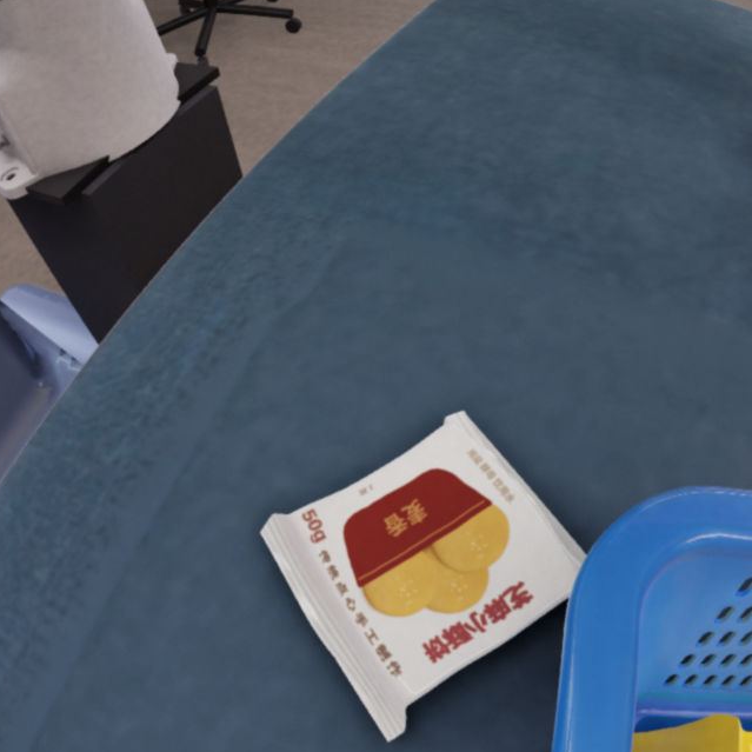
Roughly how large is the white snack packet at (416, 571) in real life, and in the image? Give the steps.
Real span ≈ 9.3 cm
Edge pixels: (319, 636), (534, 494)
Span in the image = √((534 - 319)² + (636 - 494)²) = 258 px
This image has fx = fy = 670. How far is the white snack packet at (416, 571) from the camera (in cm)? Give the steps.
Depth = focal length × real span / span in the image = 670 × 9.3 / 258 = 24.2 cm
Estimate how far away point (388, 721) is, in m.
0.220
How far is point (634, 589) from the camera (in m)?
0.141
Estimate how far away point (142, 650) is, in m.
0.248
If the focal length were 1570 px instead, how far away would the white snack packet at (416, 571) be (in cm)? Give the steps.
Depth = focal length × real span / span in the image = 1570 × 9.3 / 258 = 56.6 cm
